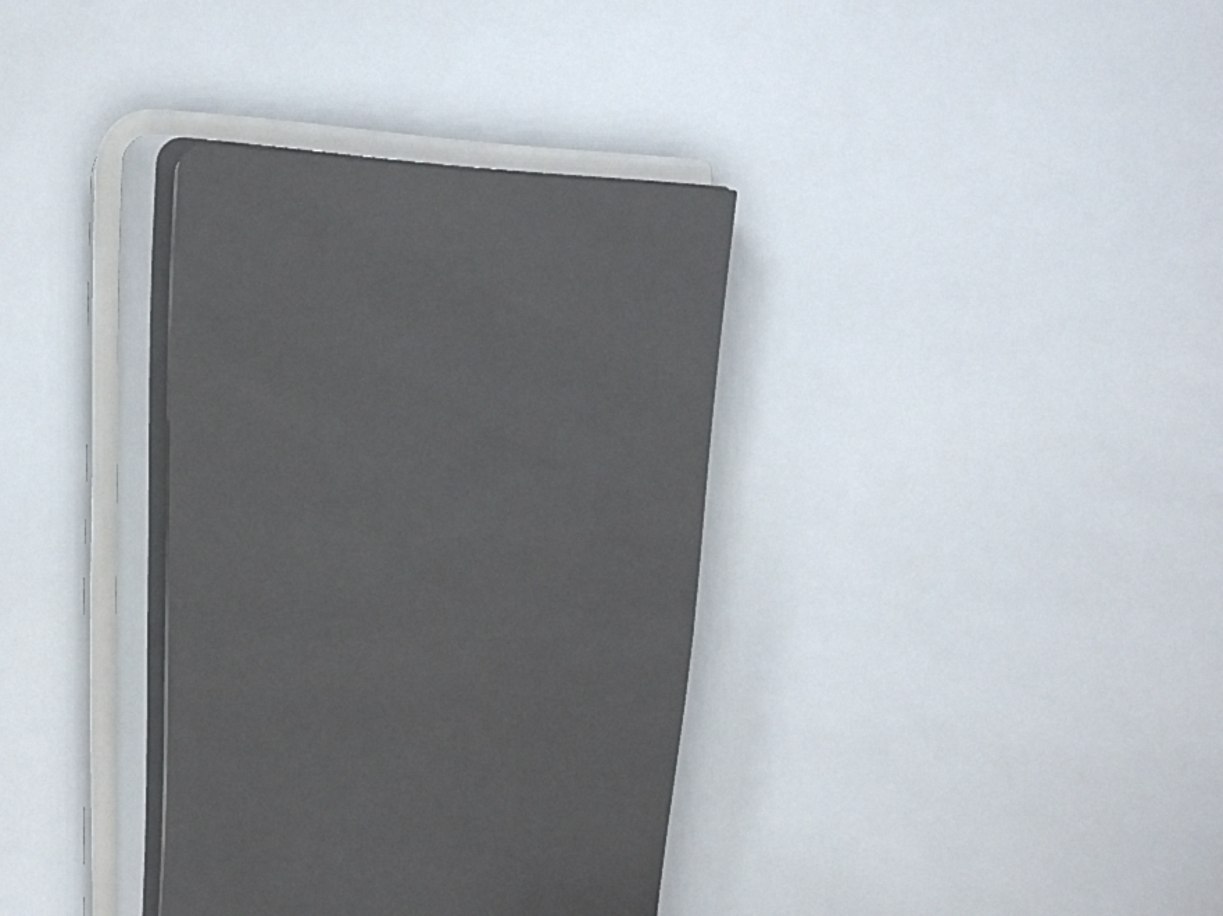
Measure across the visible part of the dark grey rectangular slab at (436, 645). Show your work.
True span ≈ 9.9 cm
Edge pixels: (90, 613), (689, 670)
Apparent span = √((689 − 90)² + (670 − 613)²) = 602 px
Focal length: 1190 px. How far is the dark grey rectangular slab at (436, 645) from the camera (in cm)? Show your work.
Depth = focal length × true span / apparent span = 1190 × 9.9 / 602 = 19.6 cm
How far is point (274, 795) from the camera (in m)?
0.191
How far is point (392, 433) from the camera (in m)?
0.181
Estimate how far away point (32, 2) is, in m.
0.193
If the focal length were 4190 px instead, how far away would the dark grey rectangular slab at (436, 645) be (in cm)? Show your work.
Depth = focal length × true span / apparent span = 4190 × 9.9 / 602 = 68.9 cm
